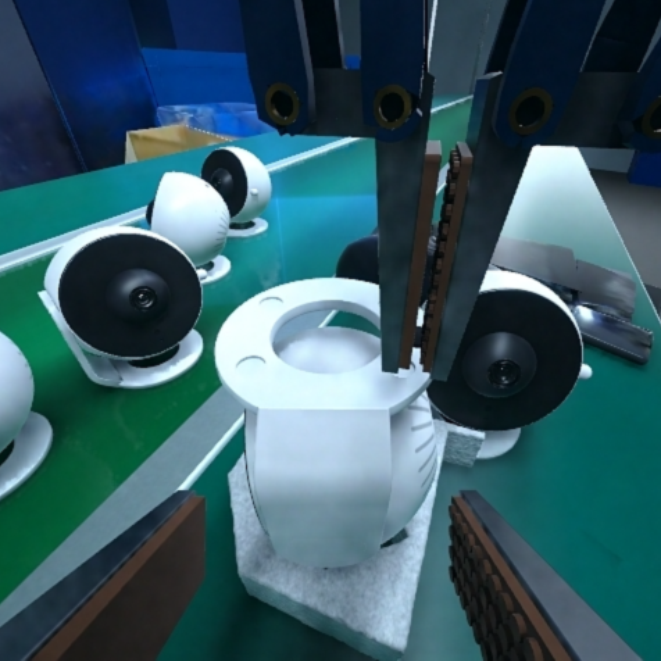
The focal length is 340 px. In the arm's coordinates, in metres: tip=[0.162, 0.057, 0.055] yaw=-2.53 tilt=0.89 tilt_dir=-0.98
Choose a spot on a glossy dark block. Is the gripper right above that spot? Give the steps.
Glossy dark block: at (618, 335)
Spot straight below the gripper: (331, 640)
Gap right in the image ~ 0.286 m
Gap up in the image ~ 0.237 m
Image right, in the arm's axes = (cos(yaw), sin(yaw)) = (cos(-2.53), sin(-2.53)) = (-0.819, -0.574)
Image up, in the arm's axes = (-sin(yaw), cos(yaw)) = (0.574, -0.819)
Move = gap right * image right + gap up * image up = 0.286 * (-0.819, -0.574) + 0.237 * (0.574, -0.819) = (-0.098, -0.358) m
Target = tip + move = (0.162, 0.057) + (-0.098, -0.358) = (0.064, -0.301) m
Distance to move = sqrt((-0.098)**2 + (-0.358)**2) = 0.371 m
Lined up (within 0.02 m)? 0.371 >= 0.02, so no
